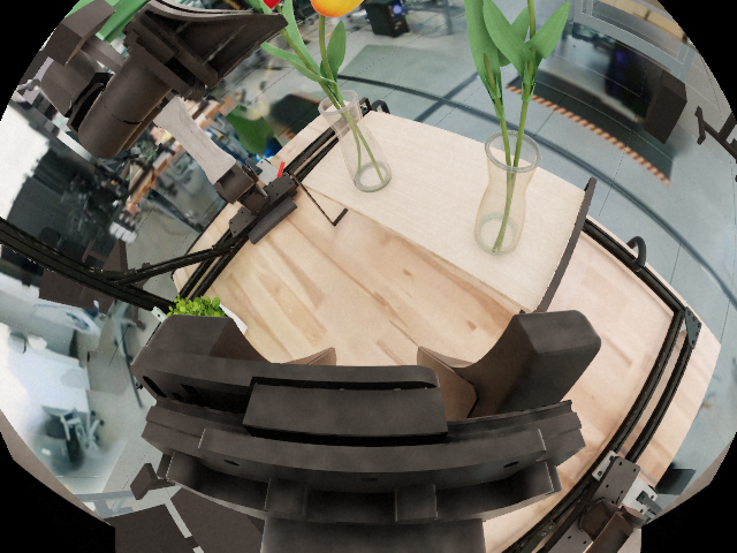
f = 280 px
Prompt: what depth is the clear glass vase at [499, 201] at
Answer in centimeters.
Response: It's 21.9 cm away.

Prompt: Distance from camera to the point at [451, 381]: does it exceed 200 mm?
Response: Nope

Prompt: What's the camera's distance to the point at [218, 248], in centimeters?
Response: 58.3 cm from the camera.

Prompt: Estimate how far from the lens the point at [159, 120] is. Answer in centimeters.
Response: I'd estimate 35.2 cm.

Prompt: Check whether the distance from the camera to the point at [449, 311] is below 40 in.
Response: Yep

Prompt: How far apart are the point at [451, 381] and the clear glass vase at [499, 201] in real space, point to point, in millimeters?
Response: Roughly 188 mm in a straight line.

